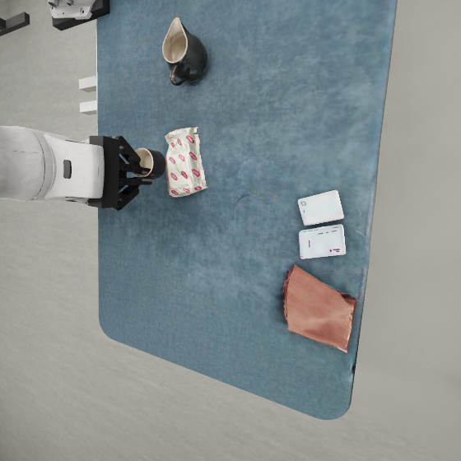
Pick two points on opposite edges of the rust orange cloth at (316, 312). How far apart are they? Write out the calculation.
Real size ~ 11.7 cm
Edge pixels: (307, 337), (328, 284)
Apparent size = sqrt((328 - 307)**2 + (337 - 284)**2) = 57 px
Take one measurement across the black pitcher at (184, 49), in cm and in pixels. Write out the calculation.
Real size ~ 8.7 cm
Edge pixels: (163, 55), (203, 44)
Apparent size = sqrt((203 - 163)**2 + (55 - 44)**2) = 41 px
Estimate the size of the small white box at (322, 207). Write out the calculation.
Real size ~ 7.0 cm
Edge pixels: (301, 213), (340, 203)
Apparent size = sqrt((340 - 301)**2 + (213 - 203)**2) = 40 px
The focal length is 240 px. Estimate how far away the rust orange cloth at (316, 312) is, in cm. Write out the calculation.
Depth = focal length * real size / apparent size = 240 * 11.7 / 57 = 49.3 cm
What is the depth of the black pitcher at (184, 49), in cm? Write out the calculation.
Depth = focal length * real size / apparent size = 240 * 8.7 / 41 = 50.9 cm
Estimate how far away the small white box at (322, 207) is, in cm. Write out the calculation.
Depth = focal length * real size / apparent size = 240 * 7.0 / 40 = 42.0 cm
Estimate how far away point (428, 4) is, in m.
0.93
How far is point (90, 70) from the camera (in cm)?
167.3
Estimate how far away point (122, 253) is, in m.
0.68
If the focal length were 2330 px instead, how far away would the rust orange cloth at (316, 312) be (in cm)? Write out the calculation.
Depth = focal length * real size / apparent size = 2330 * 11.7 / 57 = 478.3 cm
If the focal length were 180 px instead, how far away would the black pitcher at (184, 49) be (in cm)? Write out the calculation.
Depth = focal length * real size / apparent size = 180 * 8.7 / 41 = 38.2 cm
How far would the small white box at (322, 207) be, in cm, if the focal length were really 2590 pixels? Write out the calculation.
Depth = focal length * real size / apparent size = 2590 * 7.0 / 40 = 453.2 cm
